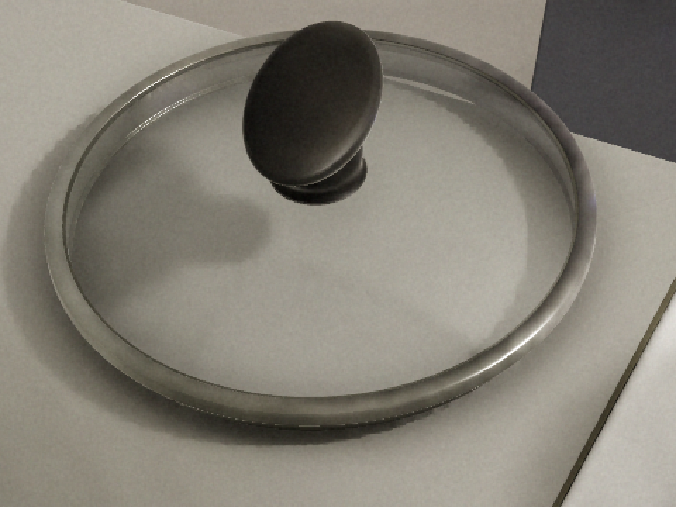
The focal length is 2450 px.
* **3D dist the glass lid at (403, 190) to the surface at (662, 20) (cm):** 36.5
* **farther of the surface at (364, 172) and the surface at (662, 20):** surface at (662, 20)
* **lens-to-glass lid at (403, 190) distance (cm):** 67.1
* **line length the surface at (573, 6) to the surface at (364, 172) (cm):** 36.2
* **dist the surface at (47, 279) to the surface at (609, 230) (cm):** 15.9
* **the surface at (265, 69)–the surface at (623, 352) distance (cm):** 12.3
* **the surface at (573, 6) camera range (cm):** 101.6
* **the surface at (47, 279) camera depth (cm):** 68.8
